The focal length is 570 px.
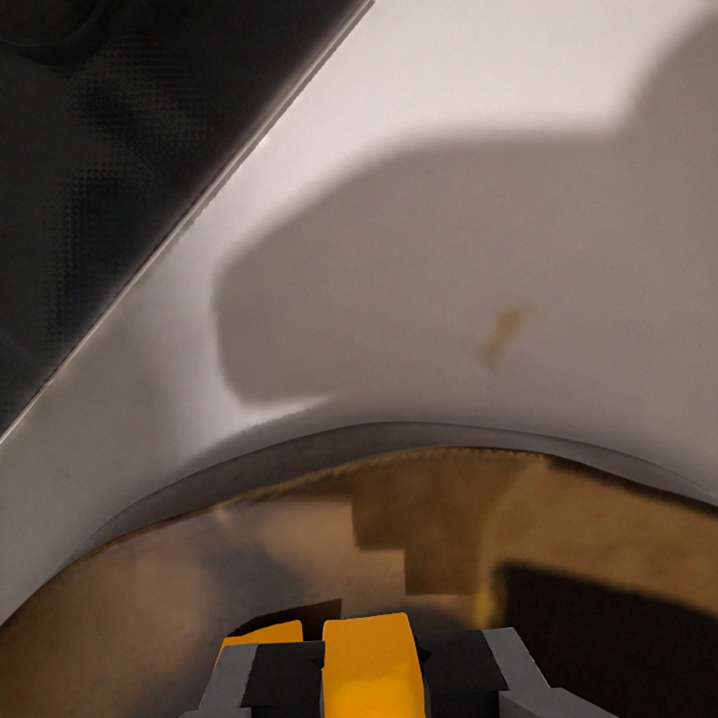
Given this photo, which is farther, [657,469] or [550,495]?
[657,469]

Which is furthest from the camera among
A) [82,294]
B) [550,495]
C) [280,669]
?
[82,294]

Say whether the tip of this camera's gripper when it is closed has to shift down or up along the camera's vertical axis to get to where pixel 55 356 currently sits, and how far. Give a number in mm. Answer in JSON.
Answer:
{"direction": "up", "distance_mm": 49}

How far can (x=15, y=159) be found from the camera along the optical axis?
5.53 inches

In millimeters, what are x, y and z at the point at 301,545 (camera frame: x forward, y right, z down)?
(119, -12, 39)

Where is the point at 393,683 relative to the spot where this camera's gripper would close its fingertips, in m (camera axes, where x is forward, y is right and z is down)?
(-0.010, 0.003, -0.005)

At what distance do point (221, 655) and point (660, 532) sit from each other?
0.301 feet

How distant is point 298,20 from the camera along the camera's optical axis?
0.137 m

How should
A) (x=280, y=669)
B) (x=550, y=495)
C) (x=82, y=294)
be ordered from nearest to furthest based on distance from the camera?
1. (x=280, y=669)
2. (x=550, y=495)
3. (x=82, y=294)

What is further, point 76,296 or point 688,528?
point 76,296

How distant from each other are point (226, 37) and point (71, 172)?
50 mm

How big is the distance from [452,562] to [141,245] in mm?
105

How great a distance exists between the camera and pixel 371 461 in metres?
0.118

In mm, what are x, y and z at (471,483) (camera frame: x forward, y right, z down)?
(118, 23, 26)

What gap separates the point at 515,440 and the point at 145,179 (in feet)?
0.359

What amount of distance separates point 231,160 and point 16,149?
0.172 ft

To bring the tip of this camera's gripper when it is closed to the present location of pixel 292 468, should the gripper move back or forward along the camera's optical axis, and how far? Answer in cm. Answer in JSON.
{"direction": "forward", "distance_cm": 4.0}

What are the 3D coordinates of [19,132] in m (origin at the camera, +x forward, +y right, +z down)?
(0.140, -0.083, -0.055)

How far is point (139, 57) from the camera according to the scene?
0.453 ft

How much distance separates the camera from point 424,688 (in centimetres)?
7.3

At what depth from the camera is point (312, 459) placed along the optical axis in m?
0.130

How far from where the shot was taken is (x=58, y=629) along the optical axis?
0.397ft

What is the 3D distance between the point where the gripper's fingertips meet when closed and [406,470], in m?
0.041

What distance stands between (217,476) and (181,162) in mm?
78

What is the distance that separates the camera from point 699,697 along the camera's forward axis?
0.408 feet

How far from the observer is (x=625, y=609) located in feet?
0.400
